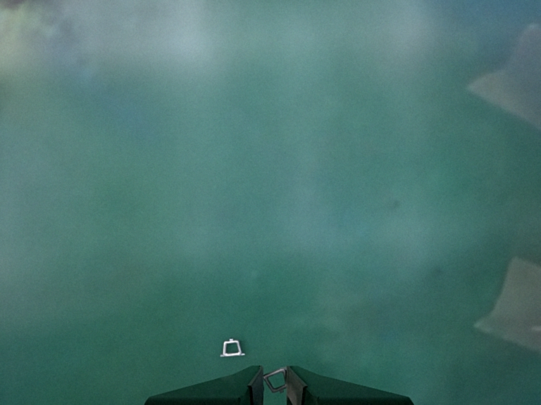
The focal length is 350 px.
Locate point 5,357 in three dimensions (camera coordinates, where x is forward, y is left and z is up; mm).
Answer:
(180, 136, -80)

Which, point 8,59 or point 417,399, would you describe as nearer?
point 8,59

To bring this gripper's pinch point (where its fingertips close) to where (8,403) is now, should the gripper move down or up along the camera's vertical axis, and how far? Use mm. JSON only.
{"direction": "down", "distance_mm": 30}

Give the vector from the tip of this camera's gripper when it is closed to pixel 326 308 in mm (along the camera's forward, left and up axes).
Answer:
(34, -27, 21)

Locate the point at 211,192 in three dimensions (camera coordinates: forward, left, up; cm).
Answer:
(17.3, 2.9, 0.5)

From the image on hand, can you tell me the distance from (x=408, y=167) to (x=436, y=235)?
0.123 feet

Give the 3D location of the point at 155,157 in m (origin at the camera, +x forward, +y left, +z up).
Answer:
(0.171, 0.056, 0.022)

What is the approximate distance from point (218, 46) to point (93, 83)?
6.2cm

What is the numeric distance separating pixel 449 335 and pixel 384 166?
95 mm

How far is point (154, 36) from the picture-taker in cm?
16.4

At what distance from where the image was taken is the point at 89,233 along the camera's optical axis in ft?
0.571

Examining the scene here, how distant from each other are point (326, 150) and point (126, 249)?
0.363ft

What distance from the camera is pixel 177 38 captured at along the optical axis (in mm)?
165

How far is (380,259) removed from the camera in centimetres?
17.8

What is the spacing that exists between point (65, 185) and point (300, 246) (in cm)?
11.9

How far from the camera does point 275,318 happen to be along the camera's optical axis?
0.180m

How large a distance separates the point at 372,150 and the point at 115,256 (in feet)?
0.450

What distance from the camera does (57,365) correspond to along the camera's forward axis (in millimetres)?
181

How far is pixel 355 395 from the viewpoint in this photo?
78mm

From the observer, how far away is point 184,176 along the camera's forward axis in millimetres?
172

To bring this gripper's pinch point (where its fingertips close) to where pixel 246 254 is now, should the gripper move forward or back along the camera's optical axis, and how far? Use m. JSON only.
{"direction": "forward", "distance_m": 0.030}

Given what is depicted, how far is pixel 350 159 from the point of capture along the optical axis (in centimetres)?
17.2

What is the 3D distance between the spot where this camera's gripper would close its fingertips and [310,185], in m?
0.089
